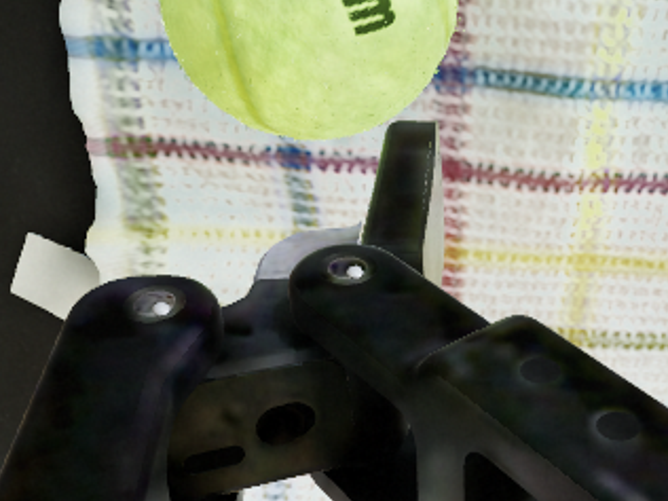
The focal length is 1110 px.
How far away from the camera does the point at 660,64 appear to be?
0.935 ft

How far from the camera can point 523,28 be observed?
28.5 cm

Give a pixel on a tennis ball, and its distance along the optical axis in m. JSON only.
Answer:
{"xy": [309, 34], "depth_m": 0.227}

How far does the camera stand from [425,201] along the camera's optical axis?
0.131m

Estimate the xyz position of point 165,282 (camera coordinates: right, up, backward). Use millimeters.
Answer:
(-16, -3, -115)

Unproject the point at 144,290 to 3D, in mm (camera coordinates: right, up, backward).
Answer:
(-18, -4, -114)

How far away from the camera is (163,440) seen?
99 mm

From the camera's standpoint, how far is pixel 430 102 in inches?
11.84

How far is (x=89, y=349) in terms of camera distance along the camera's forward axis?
10.6cm

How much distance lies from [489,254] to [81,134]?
0.119m

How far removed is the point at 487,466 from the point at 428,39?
0.515 feet

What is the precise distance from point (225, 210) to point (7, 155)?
0.062 metres

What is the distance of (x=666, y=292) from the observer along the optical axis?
0.324 m

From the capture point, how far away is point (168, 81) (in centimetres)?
30.5

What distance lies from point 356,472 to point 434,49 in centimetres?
14.0
